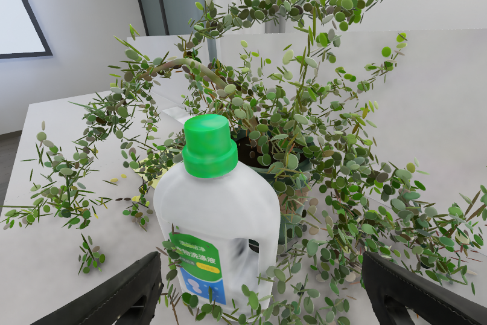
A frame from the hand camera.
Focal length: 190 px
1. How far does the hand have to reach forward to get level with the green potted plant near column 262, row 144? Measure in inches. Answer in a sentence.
Projected onto the approach axis, the distance from the fingertips to the green potted plant near column 262, row 144 comes to 5.2 inches.
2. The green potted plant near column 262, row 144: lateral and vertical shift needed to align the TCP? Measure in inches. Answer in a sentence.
In the wrist camera view, aligning the jaws with the green potted plant near column 262, row 144 takes a move of 0.5 inches right and 0.9 inches up.
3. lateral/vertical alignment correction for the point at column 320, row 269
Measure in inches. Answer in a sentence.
Aligning the claw with the point at column 320, row 269 in the gripper frame takes 4.2 inches right and 7.0 inches down.
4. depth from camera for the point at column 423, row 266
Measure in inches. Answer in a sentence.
From the lens, the point at column 423, row 266 is about 8.3 inches away.
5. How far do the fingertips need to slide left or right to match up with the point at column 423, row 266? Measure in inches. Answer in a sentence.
Laterally, the point at column 423, row 266 lies away from the gripper tips by 7.5 inches right.
